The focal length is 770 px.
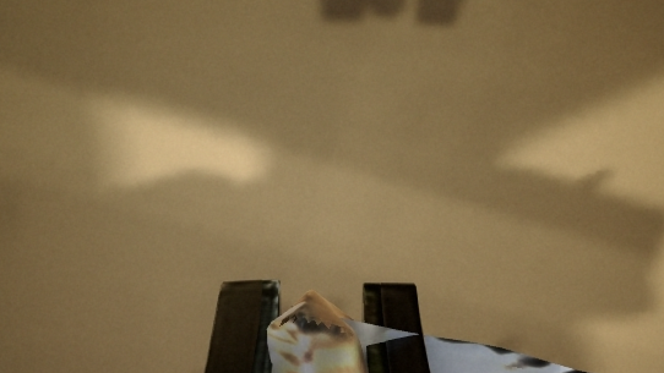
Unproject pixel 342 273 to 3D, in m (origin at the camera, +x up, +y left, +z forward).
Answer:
(-0.021, -0.002, 0.183)

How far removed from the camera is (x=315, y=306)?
83 mm

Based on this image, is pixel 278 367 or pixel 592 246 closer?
pixel 278 367

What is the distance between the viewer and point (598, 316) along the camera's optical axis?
18.8 cm

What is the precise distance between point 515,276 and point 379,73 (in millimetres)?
61

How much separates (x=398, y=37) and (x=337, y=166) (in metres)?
0.032

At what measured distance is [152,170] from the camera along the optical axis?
171 mm

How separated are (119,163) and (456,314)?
0.087 metres

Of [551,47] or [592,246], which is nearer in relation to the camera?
[551,47]

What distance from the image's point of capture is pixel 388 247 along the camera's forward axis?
17.9 cm

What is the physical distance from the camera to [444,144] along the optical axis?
0.545ft

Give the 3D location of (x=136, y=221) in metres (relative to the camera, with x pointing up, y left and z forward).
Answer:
(-0.008, 0.045, 0.177)

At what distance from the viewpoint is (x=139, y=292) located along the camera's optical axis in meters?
0.187

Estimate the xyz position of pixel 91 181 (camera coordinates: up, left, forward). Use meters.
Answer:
(0.001, 0.053, 0.173)

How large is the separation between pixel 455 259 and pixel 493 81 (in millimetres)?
45

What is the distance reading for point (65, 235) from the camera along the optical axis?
7.07 inches

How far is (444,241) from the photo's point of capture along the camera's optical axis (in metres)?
0.178

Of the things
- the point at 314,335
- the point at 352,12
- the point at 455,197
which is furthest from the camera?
the point at 455,197

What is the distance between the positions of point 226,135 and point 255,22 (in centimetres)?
2.6

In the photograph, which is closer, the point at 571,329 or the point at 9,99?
the point at 9,99

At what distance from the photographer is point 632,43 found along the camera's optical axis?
15.4cm

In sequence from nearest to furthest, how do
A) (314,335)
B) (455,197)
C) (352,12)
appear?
1. (314,335)
2. (352,12)
3. (455,197)
